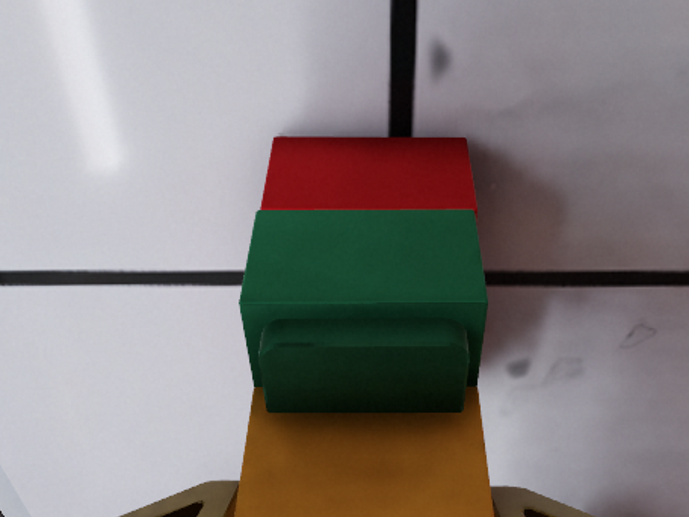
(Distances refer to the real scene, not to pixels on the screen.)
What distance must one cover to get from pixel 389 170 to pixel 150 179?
0.04 meters

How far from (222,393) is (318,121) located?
0.07 m

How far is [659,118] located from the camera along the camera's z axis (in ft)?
0.40

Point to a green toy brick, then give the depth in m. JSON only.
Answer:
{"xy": [342, 348], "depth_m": 0.094}

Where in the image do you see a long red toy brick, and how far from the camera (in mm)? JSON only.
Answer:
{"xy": [301, 159], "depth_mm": 120}

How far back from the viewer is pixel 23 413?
0.579ft

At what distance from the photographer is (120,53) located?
118 millimetres

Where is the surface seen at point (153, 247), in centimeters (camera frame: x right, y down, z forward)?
(-3.5, -0.2, 14.2)

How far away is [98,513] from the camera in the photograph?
20.4 cm

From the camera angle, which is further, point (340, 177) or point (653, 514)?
point (653, 514)

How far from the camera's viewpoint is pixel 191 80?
4.73 inches

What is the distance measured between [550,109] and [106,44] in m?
0.07

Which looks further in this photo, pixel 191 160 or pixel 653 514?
pixel 653 514

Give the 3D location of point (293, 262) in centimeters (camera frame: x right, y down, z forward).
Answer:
(-0.7, 0.1, 10.1)

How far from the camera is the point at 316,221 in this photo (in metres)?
0.11

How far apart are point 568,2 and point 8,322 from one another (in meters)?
0.12

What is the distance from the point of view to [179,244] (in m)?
0.14

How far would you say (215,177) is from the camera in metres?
0.13
